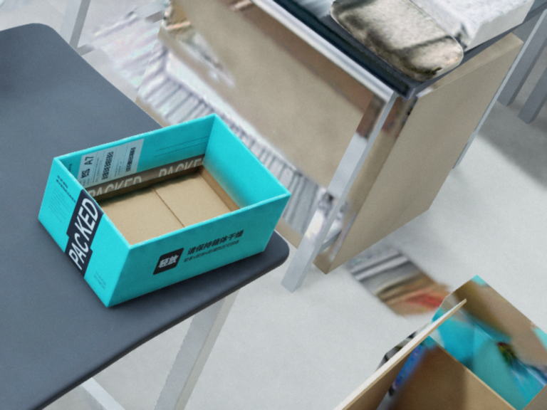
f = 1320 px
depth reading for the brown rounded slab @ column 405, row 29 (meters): 3.04
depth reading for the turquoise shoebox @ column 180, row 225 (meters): 2.36
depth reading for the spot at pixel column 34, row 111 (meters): 2.45
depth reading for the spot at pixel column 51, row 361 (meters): 2.05
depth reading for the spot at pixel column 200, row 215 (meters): 2.39
